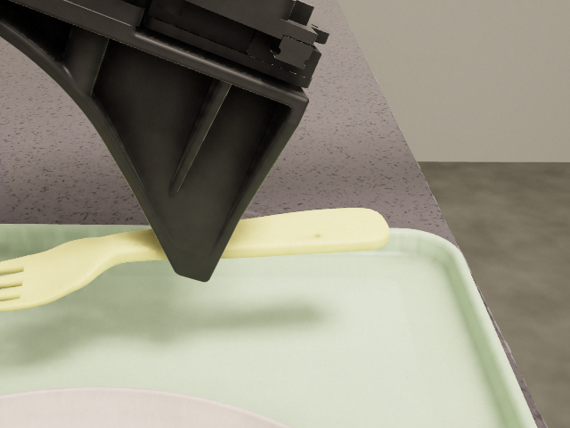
Prompt: What is the depth value of pixel [415, 266], in cm?
Response: 35.2

Prompt: Pixel [61, 312] is how far from the camera, in cm?
Response: 31.4

Prompt: Quick check: how far is pixel [61, 312] from the yellow fork seen at [48, 281], in cm?
Response: 7.1

